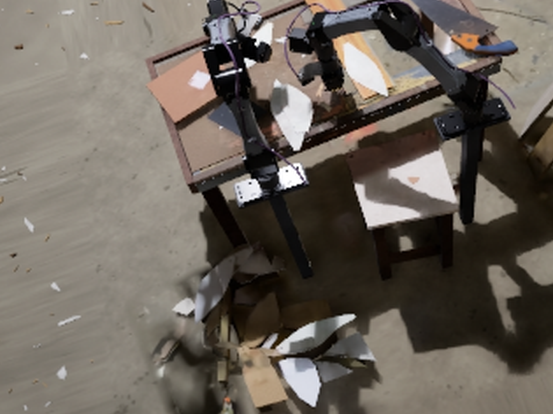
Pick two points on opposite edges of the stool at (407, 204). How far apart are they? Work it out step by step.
True size ≈ 42.6 cm
Edges: (390, 140), (422, 257)
Size in pixels = √((422 − 390)² + (257 − 140)²) = 121 px
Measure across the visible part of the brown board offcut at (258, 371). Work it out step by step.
True size ≈ 19.9 cm
Edges: (250, 349), (271, 404)
Size in pixels = √((271 − 250)² + (404 − 349)²) = 59 px
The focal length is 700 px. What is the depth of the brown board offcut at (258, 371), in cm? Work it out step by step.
Distance = focal length × true size ÷ size in pixels = 700 × 19.9 ÷ 59 = 236.1 cm
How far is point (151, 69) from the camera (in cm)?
229.5
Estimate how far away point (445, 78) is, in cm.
188.8
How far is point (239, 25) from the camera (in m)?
2.040
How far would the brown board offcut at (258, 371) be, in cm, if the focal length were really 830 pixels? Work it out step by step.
Distance = focal length × true size ÷ size in pixels = 830 × 19.9 ÷ 59 = 279.9 cm
